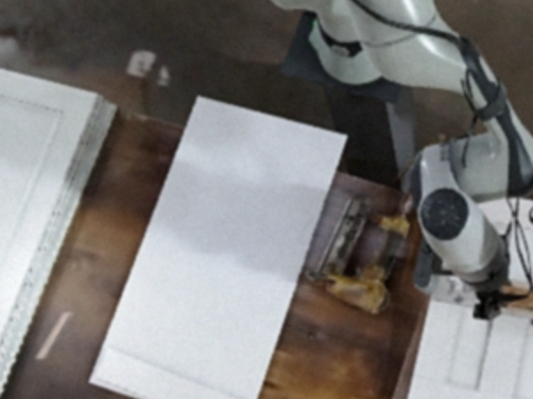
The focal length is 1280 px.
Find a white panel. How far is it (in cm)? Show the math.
Location: (225, 163)
Edge pixels: (145, 234), (296, 285)
Size in pixels = √((296 − 145)² + (285 − 234)²) = 159 px
True size ≈ 29.4 cm
Distance from the camera = focal length × true size ÷ size in pixels = 1280 × 29.4 ÷ 159 = 236.7 cm
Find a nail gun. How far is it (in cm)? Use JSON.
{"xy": [330, 272], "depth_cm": 220.7}
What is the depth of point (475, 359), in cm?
211.8
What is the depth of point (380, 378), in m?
2.162
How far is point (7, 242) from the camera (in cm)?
228.8
